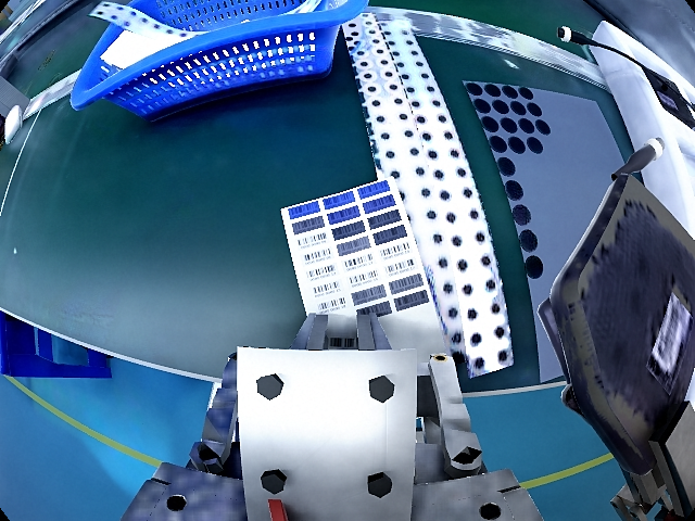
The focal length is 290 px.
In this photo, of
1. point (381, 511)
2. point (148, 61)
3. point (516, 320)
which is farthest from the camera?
point (516, 320)

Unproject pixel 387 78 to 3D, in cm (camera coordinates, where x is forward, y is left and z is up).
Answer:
(22.1, -3.5, 15.8)

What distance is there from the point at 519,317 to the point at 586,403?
118 millimetres

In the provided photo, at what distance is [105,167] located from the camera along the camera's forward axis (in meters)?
0.217

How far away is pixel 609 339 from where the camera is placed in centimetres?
7.2

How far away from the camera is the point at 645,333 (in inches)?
2.70

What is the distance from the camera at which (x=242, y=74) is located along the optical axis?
0.641 feet

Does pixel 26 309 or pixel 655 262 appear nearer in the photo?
pixel 655 262

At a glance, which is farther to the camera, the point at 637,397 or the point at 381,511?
the point at 637,397

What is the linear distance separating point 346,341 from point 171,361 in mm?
134

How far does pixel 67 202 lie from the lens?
0.213m

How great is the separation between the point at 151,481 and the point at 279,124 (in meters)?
0.237

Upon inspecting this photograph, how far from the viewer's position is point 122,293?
0.635 ft

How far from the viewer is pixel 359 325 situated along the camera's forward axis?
0.162 m

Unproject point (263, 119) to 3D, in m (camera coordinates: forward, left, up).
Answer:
(0.218, 0.070, 0.116)

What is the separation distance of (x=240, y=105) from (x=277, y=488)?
10.51 inches

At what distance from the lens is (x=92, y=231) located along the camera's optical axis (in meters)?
0.205

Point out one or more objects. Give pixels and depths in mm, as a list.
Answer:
- curved dotted strip (158,33): 204 mm
- white dotted strip (482,313): 184 mm
- blue plastic basket (329,16): 129 mm
